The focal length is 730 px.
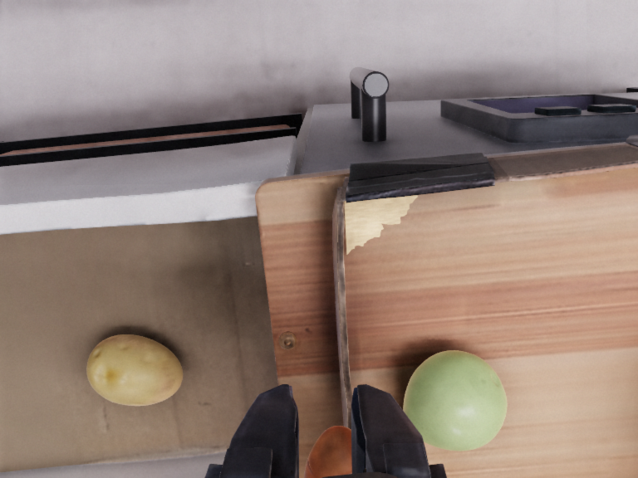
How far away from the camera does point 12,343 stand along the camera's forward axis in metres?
0.380

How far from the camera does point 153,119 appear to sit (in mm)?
780

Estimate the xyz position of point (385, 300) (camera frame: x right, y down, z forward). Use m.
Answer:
(0.025, 0.023, 0.270)

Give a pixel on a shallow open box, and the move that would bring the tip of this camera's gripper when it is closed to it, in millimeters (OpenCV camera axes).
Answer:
[407,180], offset (28, -73, 28)

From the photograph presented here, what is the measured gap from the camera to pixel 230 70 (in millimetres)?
767

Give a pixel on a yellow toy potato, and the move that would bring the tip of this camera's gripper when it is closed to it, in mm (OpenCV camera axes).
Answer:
(141, 359), offset (-87, 4, 134)

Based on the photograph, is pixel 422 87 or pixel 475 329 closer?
pixel 475 329

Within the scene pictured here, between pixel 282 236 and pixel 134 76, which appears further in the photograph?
pixel 134 76

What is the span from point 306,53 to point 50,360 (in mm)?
477

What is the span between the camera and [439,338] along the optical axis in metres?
0.274

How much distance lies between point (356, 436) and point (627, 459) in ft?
0.504

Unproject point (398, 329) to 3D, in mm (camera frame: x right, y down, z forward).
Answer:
(30, 34, 273)

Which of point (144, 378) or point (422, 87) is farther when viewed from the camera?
point (422, 87)

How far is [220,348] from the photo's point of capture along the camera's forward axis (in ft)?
1.254

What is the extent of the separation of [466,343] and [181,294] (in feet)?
0.524

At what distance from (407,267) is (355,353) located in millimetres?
39

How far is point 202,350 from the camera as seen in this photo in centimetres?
38.1

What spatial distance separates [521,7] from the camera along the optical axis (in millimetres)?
751

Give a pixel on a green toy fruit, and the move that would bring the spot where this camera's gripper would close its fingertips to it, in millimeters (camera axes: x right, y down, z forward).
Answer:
[465,414], offset (47, 5, 27)

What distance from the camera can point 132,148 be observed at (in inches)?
23.77
